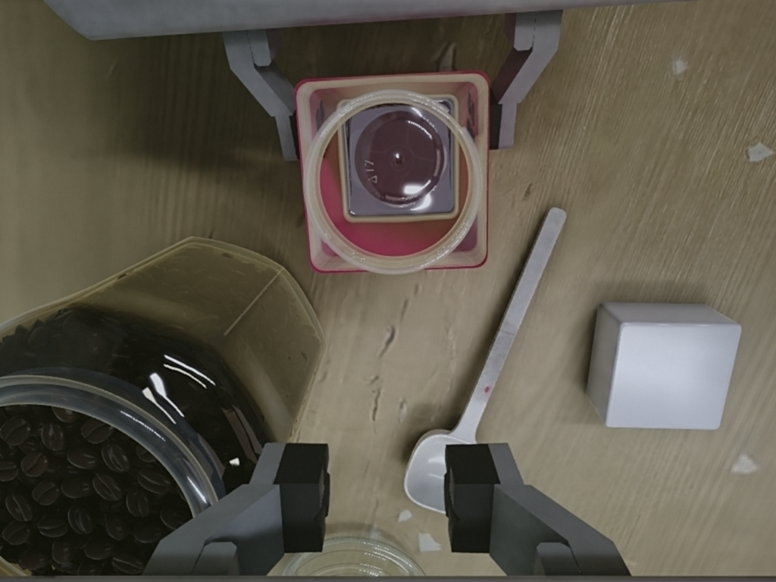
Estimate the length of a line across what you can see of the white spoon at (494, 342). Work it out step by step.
Actual size: about 17.5 cm
Endpoints: (418, 504), (558, 208)
Apparent size = sqrt((558 - 418)^2 + (504 - 208)^2) = 327 px
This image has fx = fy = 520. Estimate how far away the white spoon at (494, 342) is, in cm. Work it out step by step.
Distance = focal length * actual size / apparent size = 520 * 17.5 / 327 = 27.8 cm
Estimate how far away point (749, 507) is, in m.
0.302
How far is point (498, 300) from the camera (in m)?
0.270
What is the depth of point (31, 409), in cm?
15.6
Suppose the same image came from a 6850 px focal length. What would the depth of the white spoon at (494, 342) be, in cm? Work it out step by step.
Distance = focal length * actual size / apparent size = 6850 * 17.5 / 327 = 366.6 cm
